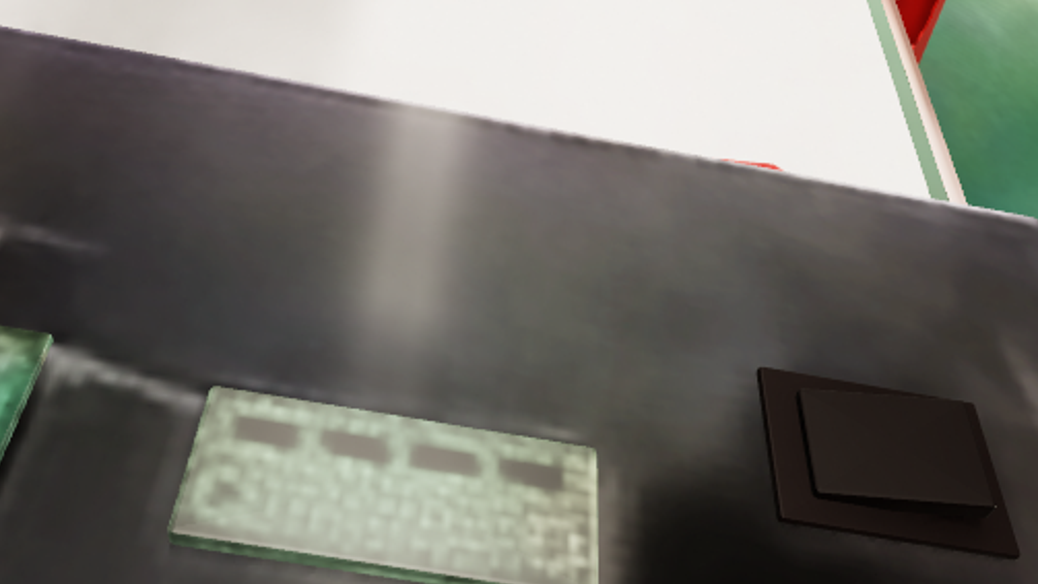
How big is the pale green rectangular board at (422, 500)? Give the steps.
Physical span: about 4.6 cm
Edges: (187, 464), (598, 527)
Apparent span = sqrt((598 - 187)^2 + (527 - 464)^2) = 416 px
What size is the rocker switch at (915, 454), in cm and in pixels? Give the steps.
Physical span: about 2.2 cm
Edges: (805, 446), (984, 460)
Apparent span = sqrt((984 - 805)^2 + (460 - 446)^2) = 180 px
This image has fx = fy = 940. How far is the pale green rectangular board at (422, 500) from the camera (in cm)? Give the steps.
Distance = focal length * physical span / apparent span = 940 * 4.6 / 416 = 10.4 cm
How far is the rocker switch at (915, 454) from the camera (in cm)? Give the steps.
Distance = focal length * physical span / apparent span = 940 * 2.2 / 180 = 11.5 cm
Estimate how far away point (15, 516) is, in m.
0.10
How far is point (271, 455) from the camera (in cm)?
10.6
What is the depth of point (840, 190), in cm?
15.6
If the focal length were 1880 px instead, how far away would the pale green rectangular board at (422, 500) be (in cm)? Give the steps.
Distance = focal length * physical span / apparent span = 1880 * 4.6 / 416 = 20.8 cm
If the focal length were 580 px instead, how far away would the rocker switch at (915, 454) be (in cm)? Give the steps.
Distance = focal length * physical span / apparent span = 580 * 2.2 / 180 = 7.1 cm
